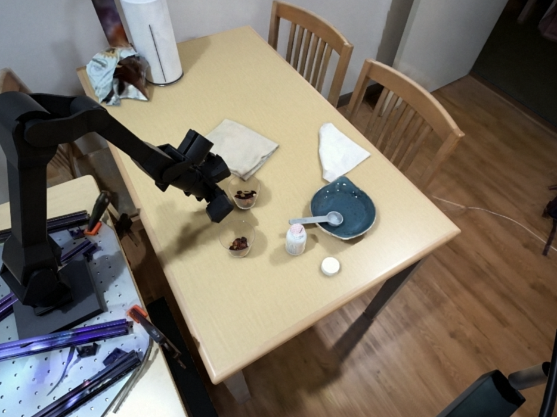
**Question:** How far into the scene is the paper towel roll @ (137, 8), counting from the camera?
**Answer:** 1050 millimetres

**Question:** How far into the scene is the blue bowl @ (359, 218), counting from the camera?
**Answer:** 929 millimetres

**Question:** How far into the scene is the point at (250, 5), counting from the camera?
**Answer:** 1578 millimetres

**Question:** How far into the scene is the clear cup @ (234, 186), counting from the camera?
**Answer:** 945 millimetres

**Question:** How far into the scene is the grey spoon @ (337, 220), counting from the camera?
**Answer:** 920 millimetres

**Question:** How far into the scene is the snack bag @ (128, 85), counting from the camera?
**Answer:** 1263 millimetres

